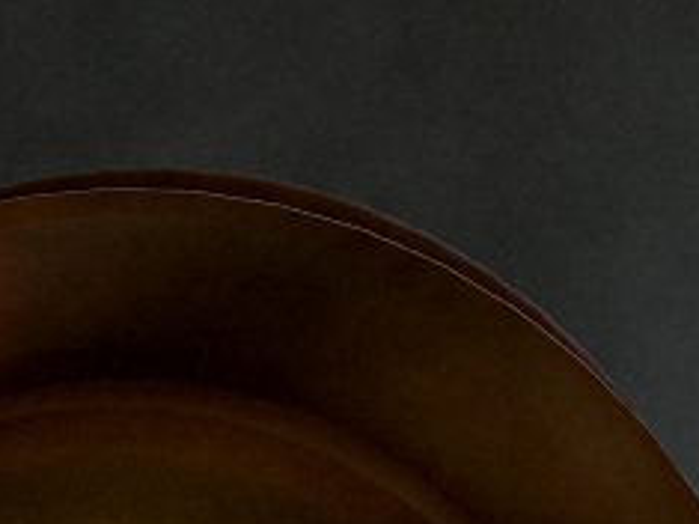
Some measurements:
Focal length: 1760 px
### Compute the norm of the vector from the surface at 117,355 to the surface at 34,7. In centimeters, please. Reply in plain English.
As the crow flies, the surface at 117,355 to the surface at 34,7 is 23.8 centimetres.

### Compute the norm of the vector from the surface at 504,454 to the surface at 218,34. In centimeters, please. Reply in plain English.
As the crow flies, the surface at 504,454 to the surface at 218,34 is 23.7 centimetres.

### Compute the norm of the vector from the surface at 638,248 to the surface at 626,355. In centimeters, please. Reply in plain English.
As the crow flies, the surface at 638,248 to the surface at 626,355 is 1.9 centimetres.

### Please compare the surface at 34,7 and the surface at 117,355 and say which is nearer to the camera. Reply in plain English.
Of the surface at 34,7 and the surface at 117,355, the lower depth value goes to the surface at 117,355.

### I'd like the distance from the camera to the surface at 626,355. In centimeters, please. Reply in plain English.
The camera depth at the surface at 626,355 is 30.1 centimetres.

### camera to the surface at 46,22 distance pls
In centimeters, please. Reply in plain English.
The surface at 46,22 appears at a camera distance of 30.0 centimetres.

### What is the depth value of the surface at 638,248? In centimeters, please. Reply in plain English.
The surface at 638,248 is at a depth of 30.4 centimetres.

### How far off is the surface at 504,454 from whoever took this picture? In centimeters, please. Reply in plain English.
Relative to the camera, the surface at 504,454 sits at a depth of 7.2 centimetres.

